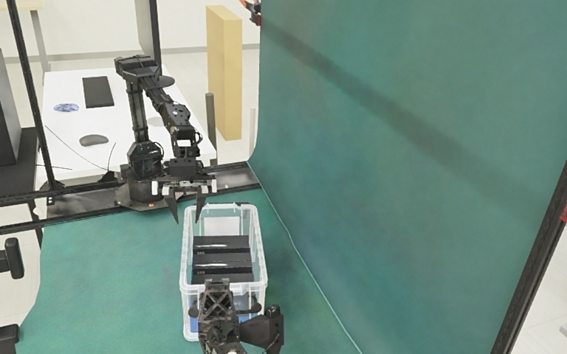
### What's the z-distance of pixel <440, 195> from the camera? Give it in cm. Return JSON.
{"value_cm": 83.3}

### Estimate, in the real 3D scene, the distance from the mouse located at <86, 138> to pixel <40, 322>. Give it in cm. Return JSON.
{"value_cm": 96.0}

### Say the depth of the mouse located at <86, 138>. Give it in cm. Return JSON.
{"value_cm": 189.5}

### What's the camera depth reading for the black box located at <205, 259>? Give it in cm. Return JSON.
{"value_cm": 115.1}

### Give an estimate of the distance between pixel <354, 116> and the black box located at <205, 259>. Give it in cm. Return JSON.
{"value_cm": 48.9}

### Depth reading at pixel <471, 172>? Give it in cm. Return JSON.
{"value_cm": 75.4}

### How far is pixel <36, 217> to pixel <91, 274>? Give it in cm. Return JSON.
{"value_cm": 51.7}

